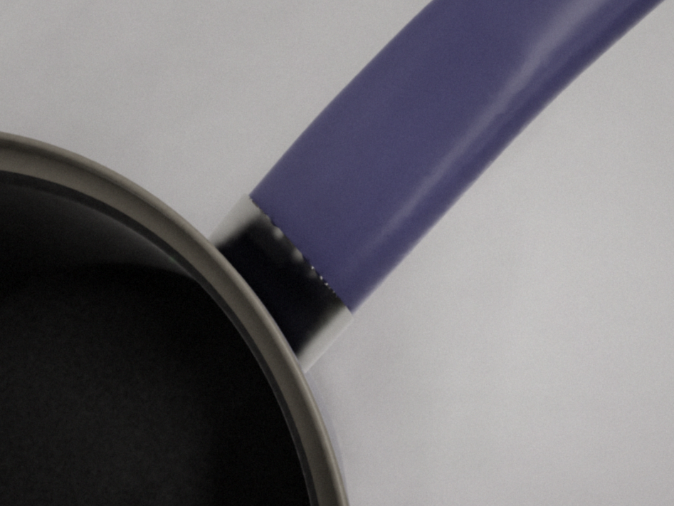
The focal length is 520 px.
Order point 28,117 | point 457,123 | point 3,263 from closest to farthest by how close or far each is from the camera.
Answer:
point 457,123 → point 3,263 → point 28,117

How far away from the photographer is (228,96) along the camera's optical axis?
20.0 centimetres

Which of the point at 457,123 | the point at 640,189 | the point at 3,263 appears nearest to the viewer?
the point at 457,123

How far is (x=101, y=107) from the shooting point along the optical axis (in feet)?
0.67

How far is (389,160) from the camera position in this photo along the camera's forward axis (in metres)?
0.10

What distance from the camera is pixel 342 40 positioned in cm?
20.2

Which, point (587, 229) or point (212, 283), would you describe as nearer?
point (212, 283)

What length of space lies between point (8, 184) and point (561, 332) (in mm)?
159

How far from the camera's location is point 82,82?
0.677 feet

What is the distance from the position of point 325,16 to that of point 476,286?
119mm

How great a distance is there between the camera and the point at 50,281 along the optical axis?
0.18 meters

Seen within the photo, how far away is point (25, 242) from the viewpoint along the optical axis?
0.15 m

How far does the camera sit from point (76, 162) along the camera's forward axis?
96 millimetres

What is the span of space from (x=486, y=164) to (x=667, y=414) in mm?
119

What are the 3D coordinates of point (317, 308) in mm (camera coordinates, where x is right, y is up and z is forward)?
(-4, -11, 103)

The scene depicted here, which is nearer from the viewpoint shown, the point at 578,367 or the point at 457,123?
the point at 457,123

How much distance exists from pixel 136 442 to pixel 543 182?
163mm

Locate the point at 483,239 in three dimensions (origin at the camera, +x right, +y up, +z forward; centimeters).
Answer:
(5.0, 0.5, 17.9)

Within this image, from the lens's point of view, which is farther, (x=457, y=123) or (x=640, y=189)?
(x=640, y=189)

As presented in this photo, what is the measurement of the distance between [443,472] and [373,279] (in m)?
0.09

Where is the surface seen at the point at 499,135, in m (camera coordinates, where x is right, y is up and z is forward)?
(0.029, 0.021, 0.094)

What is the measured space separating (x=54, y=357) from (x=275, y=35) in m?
0.14

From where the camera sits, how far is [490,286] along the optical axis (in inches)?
6.90
